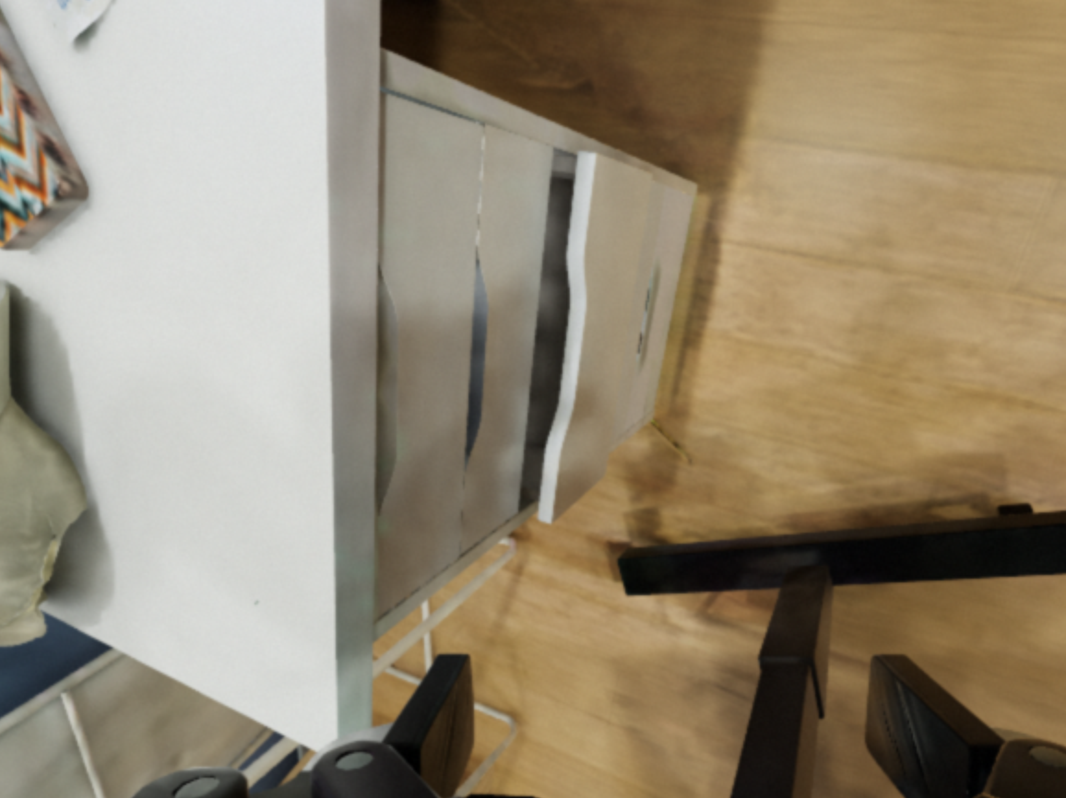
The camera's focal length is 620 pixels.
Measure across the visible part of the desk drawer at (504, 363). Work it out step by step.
Real span ≈ 32.2 cm
Endpoints: (496, 528), (517, 134)
Apparent span = √((517 − 496)² + (528 − 134)²) = 395 px
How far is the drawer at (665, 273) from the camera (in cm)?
87.5
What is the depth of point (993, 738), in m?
0.099
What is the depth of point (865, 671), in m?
1.063
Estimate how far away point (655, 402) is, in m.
1.046
